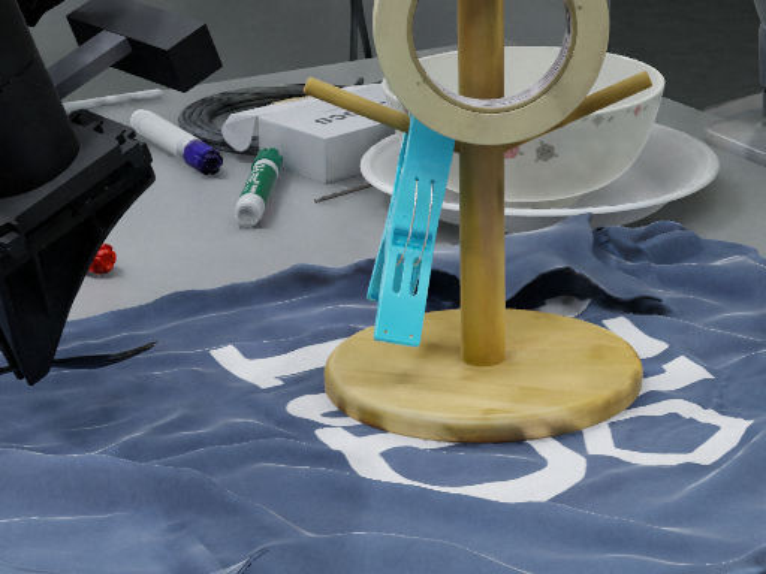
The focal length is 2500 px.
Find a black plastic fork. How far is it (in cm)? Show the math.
Position in the image: (89, 360)
Edge pixels: (54, 367), (143, 351)
Size in pixels = √((143 − 54)² + (367 − 351)²) = 90 px
Physical size ≈ 4.9 cm
Depth = focal length × physical size ÷ size in pixels = 2500 × 4.9 ÷ 90 = 136.1 cm
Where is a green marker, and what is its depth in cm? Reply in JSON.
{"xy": [253, 196], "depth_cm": 156.2}
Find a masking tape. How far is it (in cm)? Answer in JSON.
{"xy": [588, 29], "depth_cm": 119.7}
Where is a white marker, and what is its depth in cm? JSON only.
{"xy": [151, 130], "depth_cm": 172.7}
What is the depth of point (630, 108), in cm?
152.0
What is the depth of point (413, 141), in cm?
123.9
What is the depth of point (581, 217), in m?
1.48
